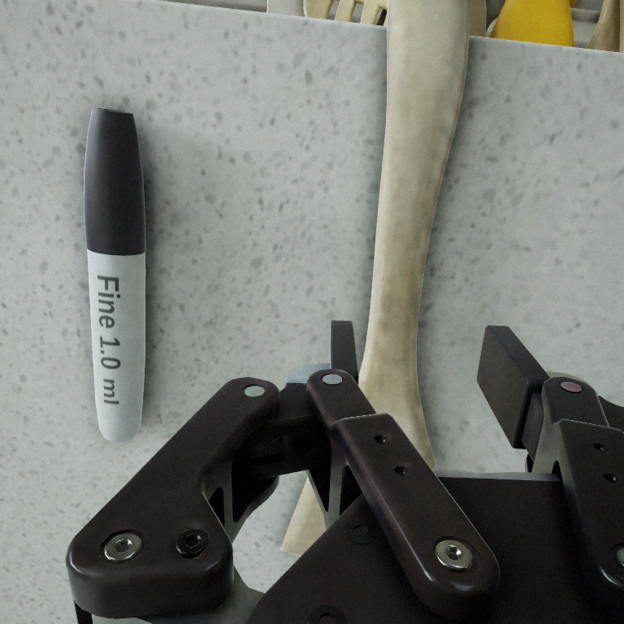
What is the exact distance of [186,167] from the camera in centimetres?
20.0

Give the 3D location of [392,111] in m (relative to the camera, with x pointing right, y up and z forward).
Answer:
(0.029, 0.072, 0.183)

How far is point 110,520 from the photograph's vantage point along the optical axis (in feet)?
0.263

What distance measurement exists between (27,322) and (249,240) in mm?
107

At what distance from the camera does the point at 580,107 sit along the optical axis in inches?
7.44

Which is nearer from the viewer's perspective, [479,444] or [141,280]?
[141,280]

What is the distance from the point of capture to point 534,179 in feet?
0.651

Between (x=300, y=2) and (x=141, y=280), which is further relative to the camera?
(x=300, y=2)

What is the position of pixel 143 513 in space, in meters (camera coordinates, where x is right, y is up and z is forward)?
(-0.027, -0.032, 0.082)

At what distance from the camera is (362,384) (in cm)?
21.9

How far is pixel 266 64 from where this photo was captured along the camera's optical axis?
7.34 inches

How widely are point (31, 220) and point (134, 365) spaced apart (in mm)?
72

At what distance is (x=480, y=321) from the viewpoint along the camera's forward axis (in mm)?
220

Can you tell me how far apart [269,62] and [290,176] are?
0.041m

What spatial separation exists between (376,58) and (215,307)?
0.116m

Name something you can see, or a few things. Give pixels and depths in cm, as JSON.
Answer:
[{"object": "marker", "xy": [112, 374], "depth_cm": 21.3}, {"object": "light wooden spatula", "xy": [390, 358], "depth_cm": 21.2}]

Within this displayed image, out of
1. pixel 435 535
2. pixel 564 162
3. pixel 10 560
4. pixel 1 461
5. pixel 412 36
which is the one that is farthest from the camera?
pixel 10 560

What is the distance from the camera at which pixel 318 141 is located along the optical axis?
196mm
